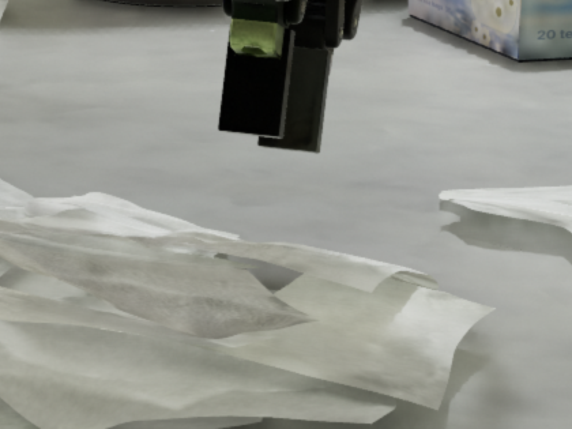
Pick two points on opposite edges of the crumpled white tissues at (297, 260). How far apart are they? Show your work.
True size: about 13.8 cm
Edge pixels: (50, 215), (438, 286)
Size in pixels = sqrt((438 - 50)^2 + (286 - 215)^2) = 394 px
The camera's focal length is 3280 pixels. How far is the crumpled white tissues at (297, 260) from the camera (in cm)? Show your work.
Distance = focal length * true size / size in pixels = 3280 * 13.8 / 394 = 114.9 cm
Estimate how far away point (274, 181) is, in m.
1.33
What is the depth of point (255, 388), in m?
1.01
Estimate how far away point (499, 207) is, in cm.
124.9
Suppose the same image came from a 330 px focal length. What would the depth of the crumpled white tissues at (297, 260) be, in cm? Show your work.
Distance = focal length * true size / size in pixels = 330 * 13.8 / 394 = 11.6 cm
